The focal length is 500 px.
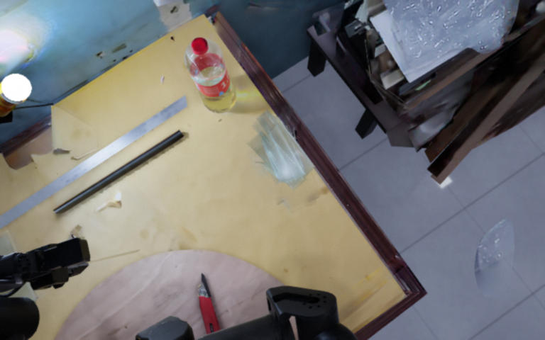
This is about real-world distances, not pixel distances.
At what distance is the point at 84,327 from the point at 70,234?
0.722 ft

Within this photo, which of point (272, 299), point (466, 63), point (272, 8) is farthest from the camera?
point (272, 8)

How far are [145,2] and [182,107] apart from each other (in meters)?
0.262

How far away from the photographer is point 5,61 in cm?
104.3

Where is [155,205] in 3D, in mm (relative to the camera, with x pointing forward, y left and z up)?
(1213, 285, -85)

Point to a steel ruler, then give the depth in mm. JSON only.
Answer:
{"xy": [60, 182], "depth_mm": 1224}

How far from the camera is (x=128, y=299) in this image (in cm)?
116.2

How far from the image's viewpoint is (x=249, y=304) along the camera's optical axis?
1.158 metres

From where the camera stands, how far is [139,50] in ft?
4.290

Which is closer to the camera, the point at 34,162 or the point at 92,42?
the point at 92,42

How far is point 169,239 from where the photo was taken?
3.923ft

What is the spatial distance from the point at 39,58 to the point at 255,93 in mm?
501

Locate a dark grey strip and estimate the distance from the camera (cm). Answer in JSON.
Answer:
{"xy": [143, 159], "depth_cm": 122.3}

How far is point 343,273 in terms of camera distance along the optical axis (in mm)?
1176

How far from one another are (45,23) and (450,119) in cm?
126.4

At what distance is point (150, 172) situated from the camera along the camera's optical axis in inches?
48.45

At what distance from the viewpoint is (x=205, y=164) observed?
1234mm

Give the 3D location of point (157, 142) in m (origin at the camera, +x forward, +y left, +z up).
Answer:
(1.247, 0.287, 0.068)

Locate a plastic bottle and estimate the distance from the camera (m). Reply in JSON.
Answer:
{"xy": [211, 93], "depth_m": 1.135}

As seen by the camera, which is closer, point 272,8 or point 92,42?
point 92,42
